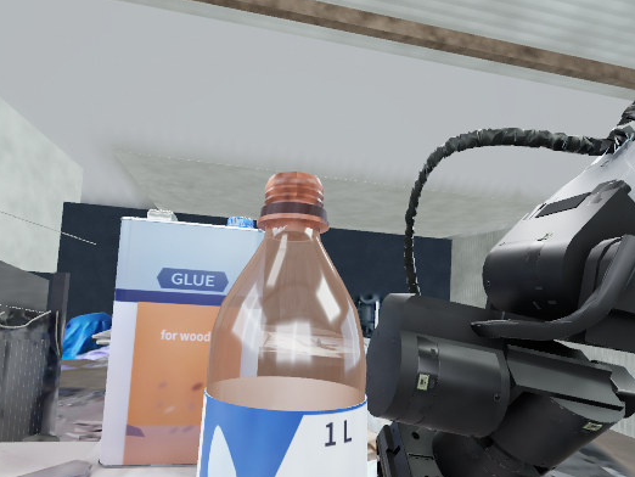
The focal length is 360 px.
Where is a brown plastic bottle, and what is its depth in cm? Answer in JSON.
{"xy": [257, 456], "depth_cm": 11.9}
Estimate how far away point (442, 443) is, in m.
0.249
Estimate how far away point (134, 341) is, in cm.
41.9
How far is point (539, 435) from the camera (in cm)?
19.0
